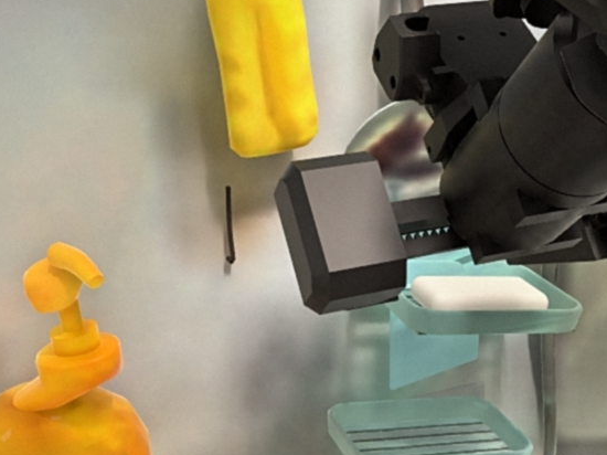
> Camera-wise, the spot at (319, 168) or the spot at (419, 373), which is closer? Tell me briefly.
The spot at (319, 168), it seems.
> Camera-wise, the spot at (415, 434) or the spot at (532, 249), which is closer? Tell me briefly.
The spot at (532, 249), it seems.
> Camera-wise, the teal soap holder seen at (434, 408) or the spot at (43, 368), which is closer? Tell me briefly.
The spot at (43, 368), it seems.
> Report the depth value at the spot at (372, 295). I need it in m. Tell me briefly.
I'd say 0.384 m.
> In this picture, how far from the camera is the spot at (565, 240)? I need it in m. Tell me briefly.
It's about 0.394 m away.
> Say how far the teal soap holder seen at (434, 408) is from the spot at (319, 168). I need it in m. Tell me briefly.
They're about 0.343 m apart.
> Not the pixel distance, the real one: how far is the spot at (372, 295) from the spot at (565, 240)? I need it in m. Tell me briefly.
Approximately 0.086 m.
